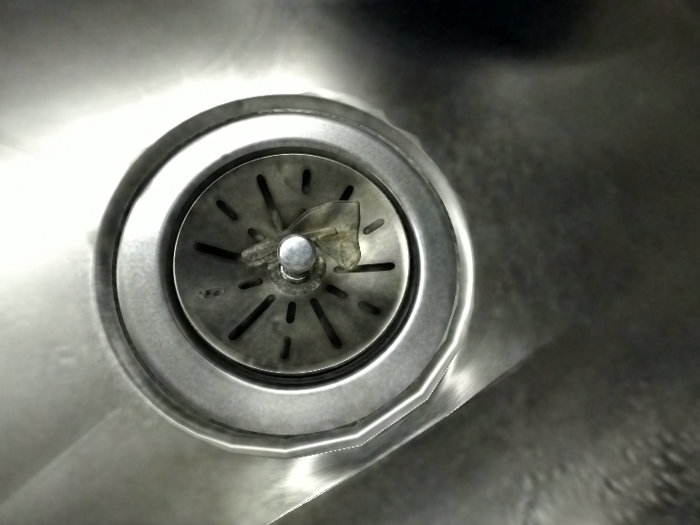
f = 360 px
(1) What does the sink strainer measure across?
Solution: 0.083 meters
